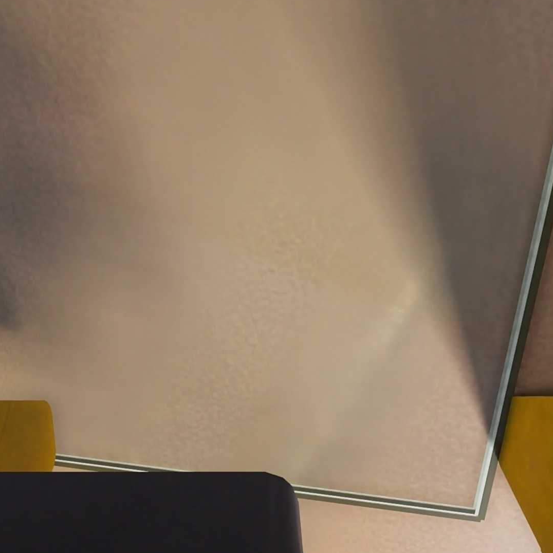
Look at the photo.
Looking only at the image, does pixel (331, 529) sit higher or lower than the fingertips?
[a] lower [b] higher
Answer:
a
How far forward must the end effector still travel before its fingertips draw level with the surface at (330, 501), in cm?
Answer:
0.7 centimetres
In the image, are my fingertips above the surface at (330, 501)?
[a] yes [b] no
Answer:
a
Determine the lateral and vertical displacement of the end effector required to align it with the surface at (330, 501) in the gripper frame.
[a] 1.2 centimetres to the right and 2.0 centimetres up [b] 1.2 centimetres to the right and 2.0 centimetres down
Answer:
b
